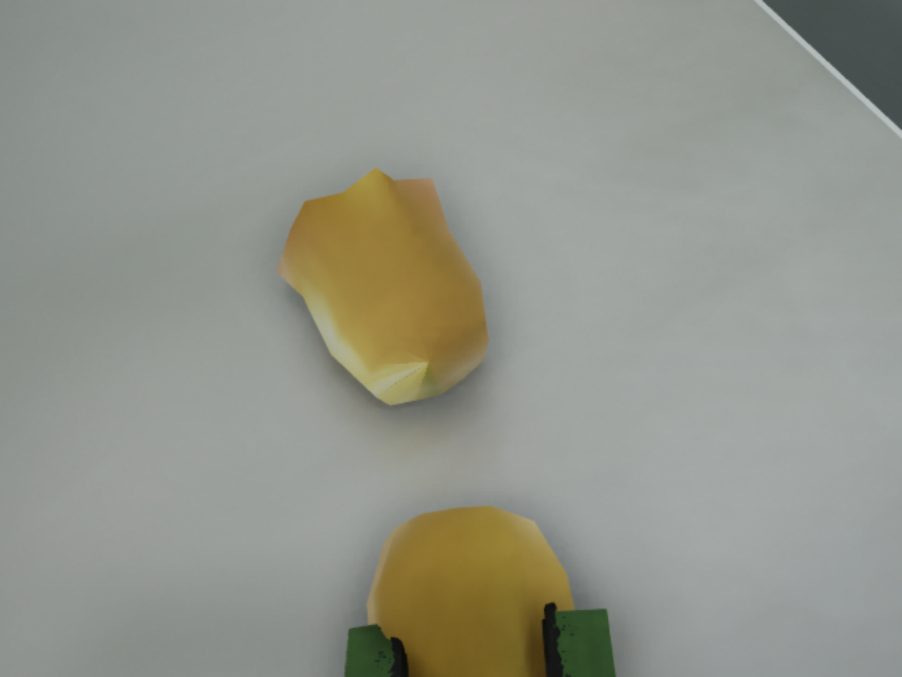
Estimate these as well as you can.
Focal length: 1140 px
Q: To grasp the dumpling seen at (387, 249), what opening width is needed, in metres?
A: 0.027
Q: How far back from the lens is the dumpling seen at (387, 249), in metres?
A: 0.185
